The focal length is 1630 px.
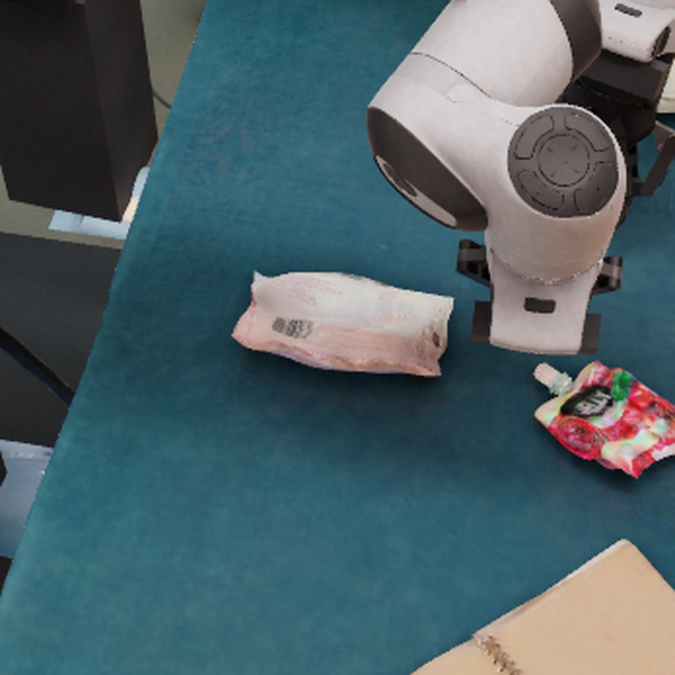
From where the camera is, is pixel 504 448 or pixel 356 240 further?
pixel 356 240

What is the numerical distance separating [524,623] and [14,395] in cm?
98.3

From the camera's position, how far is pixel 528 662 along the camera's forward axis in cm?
121.6

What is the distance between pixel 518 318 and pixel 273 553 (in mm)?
295

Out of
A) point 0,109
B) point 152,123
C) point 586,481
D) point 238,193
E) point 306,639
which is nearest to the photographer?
point 306,639

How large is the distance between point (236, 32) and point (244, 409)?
458mm

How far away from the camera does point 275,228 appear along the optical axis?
1485 millimetres

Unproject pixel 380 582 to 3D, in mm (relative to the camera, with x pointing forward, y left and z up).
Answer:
(1266, -33, -191)

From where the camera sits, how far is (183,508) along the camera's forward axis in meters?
1.307

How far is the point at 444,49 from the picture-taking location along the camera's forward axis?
1.056 m

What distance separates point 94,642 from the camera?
123.5cm

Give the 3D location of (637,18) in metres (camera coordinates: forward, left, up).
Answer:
(1.296, -0.236, 0.252)

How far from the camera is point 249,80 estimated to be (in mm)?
1600

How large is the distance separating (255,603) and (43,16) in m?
0.735

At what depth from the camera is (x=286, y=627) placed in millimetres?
1242

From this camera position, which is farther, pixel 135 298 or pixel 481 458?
pixel 135 298

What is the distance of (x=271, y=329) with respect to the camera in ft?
4.504
